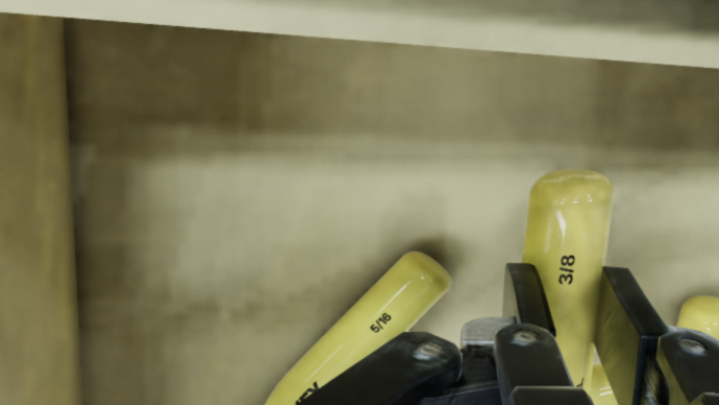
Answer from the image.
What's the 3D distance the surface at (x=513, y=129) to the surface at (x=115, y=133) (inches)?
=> 4.8 in
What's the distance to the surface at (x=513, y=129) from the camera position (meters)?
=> 0.210 m
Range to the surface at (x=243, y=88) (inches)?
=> 7.8 in
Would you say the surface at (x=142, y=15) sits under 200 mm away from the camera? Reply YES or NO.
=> YES
